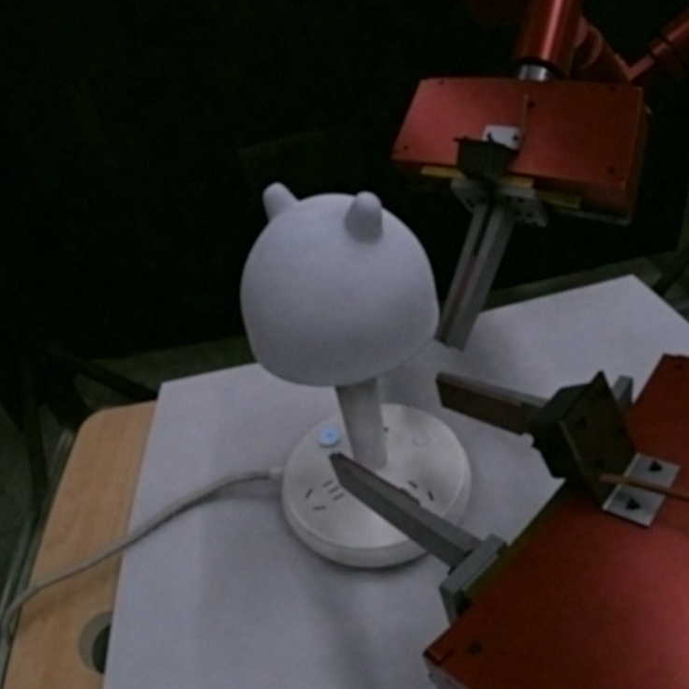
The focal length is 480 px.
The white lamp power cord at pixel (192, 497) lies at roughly 12.4 inches from the camera.
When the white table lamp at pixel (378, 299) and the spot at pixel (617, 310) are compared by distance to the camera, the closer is the white table lamp at pixel (378, 299).
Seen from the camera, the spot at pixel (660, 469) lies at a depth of 5.1 inches.
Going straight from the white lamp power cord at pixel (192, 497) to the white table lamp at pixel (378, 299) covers 8.8 inches.
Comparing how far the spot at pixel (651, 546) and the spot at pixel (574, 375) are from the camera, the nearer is the spot at pixel (651, 546).
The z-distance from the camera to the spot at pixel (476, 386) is 9.1 inches.
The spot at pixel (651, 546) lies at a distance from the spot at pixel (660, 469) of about 1.1 inches.
